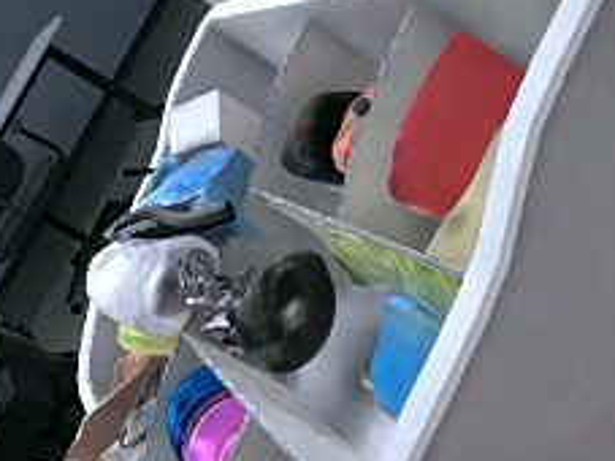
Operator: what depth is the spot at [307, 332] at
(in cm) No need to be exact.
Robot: 21 centimeters
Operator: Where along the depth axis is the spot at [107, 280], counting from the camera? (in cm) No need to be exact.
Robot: 25 centimeters
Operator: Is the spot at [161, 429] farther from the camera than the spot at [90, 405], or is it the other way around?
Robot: the spot at [90, 405]
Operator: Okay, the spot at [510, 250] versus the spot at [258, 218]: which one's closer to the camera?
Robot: the spot at [510, 250]
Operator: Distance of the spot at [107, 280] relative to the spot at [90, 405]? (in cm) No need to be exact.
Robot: 8 centimeters
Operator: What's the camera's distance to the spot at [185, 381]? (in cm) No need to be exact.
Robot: 24 centimeters
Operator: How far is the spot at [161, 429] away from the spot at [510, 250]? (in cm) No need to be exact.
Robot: 14 centimeters
